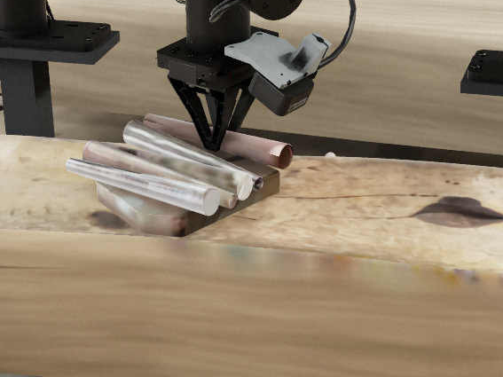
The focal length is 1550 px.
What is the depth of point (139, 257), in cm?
132.2
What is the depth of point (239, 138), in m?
1.393
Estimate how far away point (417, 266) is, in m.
1.265
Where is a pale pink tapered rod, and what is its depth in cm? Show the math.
Pixel: (271, 151)
Endpoints: (223, 137), (291, 158)
Size in pixels = sqrt((291 - 223)^2 + (158 - 137)^2) = 71 px
Real size ≈ 6.7 cm
Distance from the camera = focal length * real size / size in pixels = 1550 * 6.7 / 71 = 146.3 cm
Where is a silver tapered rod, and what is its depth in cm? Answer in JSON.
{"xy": [187, 192], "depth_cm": 130.1}
